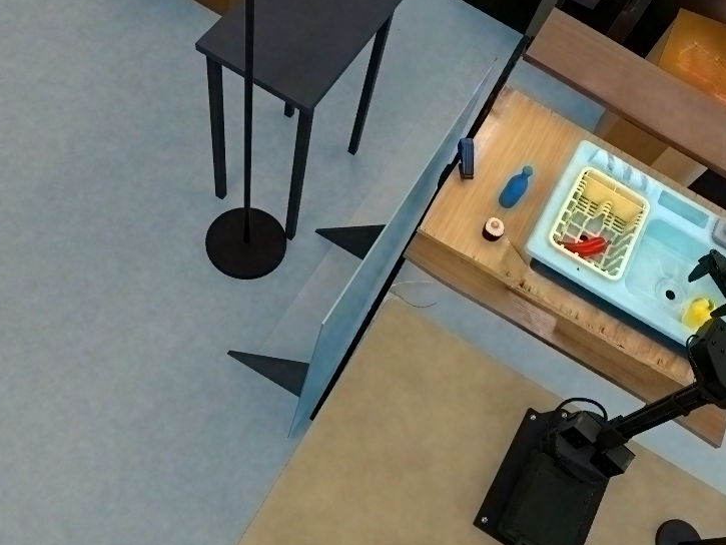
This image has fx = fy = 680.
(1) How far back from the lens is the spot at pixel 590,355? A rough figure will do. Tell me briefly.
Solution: Estimated at 110 cm.
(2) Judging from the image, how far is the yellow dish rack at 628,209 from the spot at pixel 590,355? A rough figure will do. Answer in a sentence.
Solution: The distance is about 26 cm.
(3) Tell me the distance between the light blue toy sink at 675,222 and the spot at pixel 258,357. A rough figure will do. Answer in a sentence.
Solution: That's roughly 100 cm.
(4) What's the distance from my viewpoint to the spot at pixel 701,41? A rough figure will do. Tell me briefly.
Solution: 182 cm from the camera.
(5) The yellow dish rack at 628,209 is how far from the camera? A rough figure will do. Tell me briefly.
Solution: Roughly 113 cm.
